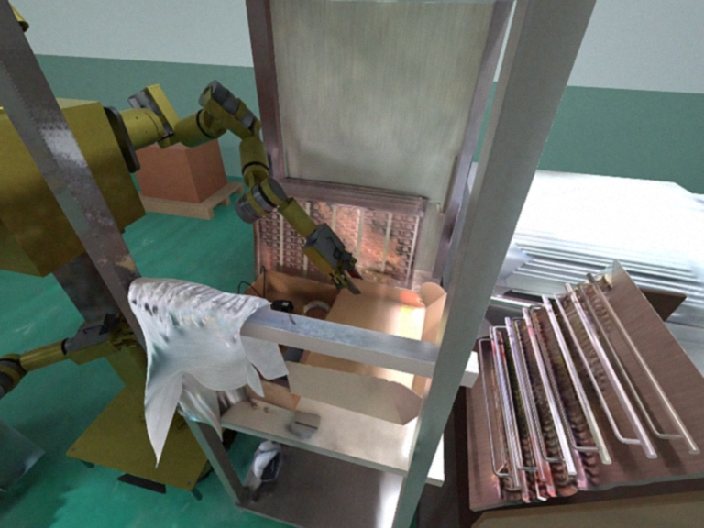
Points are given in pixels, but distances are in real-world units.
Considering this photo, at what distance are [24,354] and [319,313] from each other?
2.278 ft

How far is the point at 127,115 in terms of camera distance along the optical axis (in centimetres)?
84.2

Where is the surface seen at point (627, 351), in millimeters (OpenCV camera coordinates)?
(497, 158, 556)

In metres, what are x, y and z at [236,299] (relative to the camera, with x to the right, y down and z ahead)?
(-0.179, 0.054, 0.476)

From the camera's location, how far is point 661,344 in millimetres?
521

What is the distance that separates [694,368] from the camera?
0.467 meters

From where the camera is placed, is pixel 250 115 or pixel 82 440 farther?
pixel 82 440

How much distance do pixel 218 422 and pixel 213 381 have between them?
18.0 cm

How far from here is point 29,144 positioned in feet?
1.174

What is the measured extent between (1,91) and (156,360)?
0.384m

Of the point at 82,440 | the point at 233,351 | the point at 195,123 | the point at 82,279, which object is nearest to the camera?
the point at 233,351

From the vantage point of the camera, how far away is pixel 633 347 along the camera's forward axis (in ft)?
1.712

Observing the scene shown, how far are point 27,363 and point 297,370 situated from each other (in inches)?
24.19

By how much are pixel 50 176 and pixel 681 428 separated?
0.880 meters

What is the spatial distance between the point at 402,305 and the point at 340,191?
0.414 meters

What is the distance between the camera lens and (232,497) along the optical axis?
3.541 feet

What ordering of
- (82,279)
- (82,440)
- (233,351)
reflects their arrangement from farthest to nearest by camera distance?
(82,440) > (82,279) > (233,351)

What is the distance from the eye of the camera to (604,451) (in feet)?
1.516

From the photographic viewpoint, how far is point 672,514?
1.484ft

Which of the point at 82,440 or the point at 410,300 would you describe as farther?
the point at 82,440

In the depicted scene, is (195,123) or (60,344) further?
(195,123)

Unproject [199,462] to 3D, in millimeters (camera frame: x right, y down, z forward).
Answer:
(-538, 700, 1087)

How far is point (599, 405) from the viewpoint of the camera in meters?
0.534
